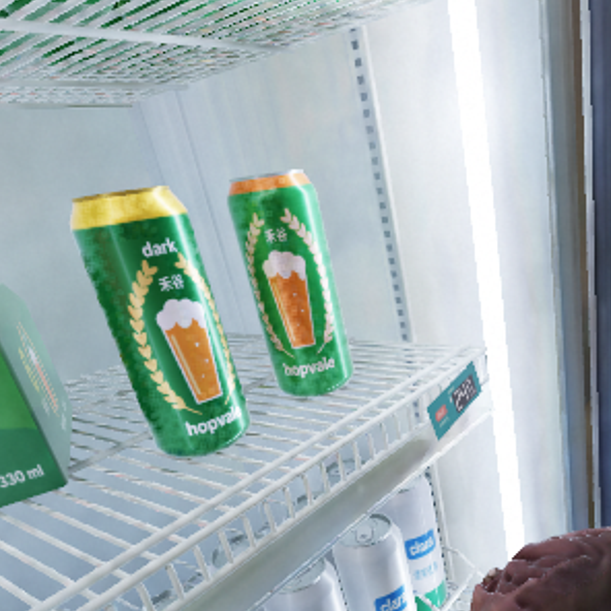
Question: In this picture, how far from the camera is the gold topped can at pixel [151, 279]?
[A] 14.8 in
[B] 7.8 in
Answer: [A]

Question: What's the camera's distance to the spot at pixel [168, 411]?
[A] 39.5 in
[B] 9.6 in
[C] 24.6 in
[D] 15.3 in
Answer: [D]

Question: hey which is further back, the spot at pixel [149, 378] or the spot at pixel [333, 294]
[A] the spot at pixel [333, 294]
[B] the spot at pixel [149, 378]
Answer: [A]

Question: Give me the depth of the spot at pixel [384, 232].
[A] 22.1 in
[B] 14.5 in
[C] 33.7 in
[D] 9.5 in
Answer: [A]

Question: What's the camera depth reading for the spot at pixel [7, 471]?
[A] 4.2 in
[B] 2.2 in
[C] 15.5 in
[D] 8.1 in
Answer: [C]

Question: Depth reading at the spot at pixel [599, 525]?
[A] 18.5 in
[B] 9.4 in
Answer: [A]

